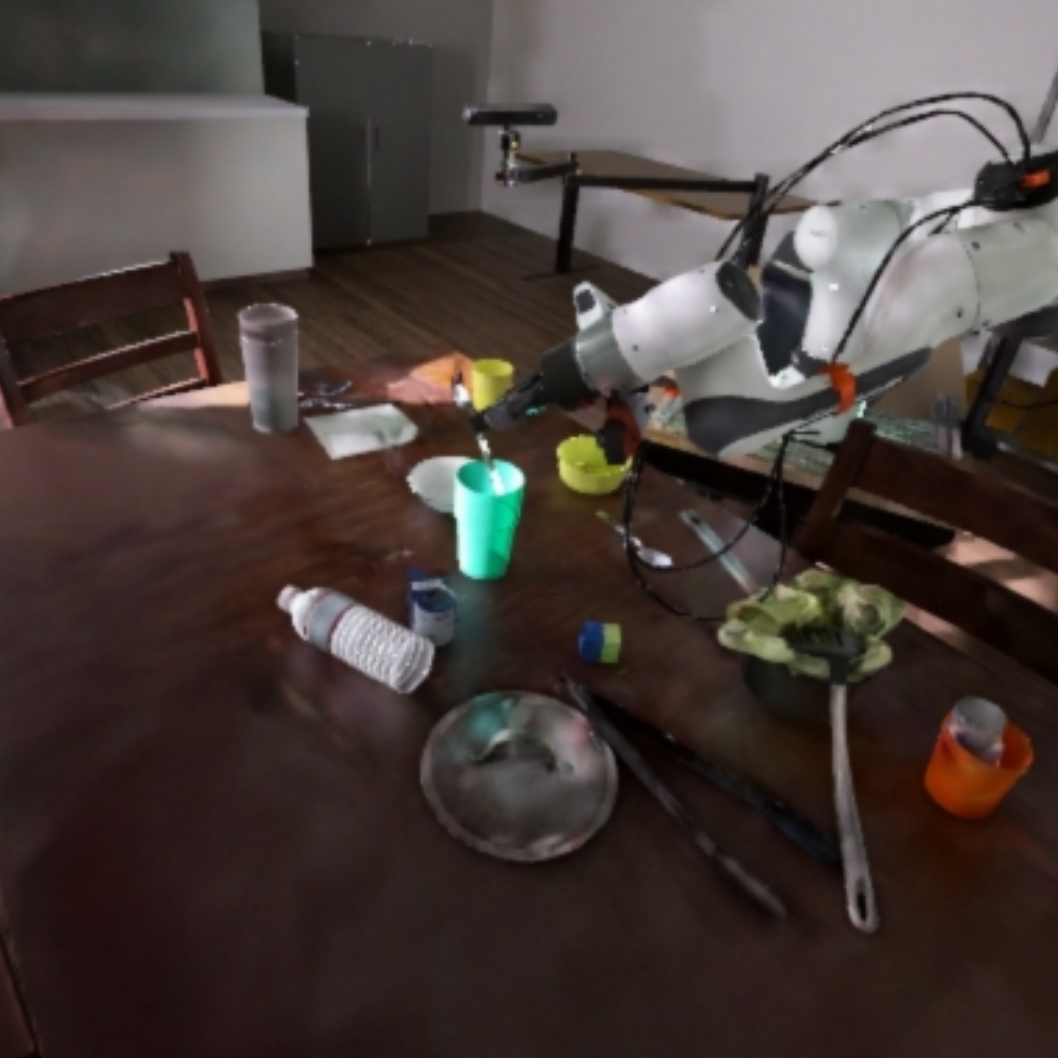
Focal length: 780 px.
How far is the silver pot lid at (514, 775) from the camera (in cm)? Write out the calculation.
Real size ≈ 19.4 cm
Edge pixels: (420, 775), (618, 775)
Apparent size = 618 − 420 = 198 px
Distance = focal length × real size ÷ apparent size = 780 × 19.4 ÷ 198 = 76.4 cm
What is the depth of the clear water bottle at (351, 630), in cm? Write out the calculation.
Real size ≈ 18.1 cm
Edge pixels: (291, 598), (428, 673)
Apparent size = √((428 − 291)² + (673 − 598)²) = 156 px
Distance = focal length × real size ÷ apparent size = 780 × 18.1 ÷ 156 = 90.5 cm
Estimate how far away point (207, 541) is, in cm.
104.3
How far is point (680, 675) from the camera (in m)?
0.900
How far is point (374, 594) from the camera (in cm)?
97.8
